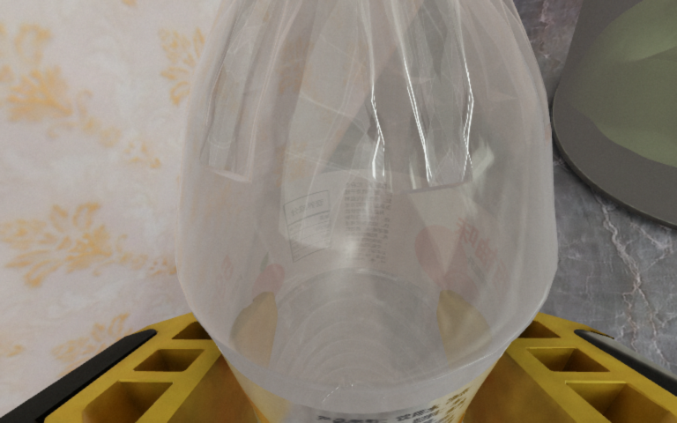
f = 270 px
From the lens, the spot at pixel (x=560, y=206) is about 8.4 in away.
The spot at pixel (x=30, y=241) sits 6.1 in from the camera.
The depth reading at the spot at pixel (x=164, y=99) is 7.1 in.
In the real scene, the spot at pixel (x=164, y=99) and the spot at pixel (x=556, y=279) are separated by 11.9 in, point to point.
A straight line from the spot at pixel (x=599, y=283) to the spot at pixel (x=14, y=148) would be 14.2 in long.
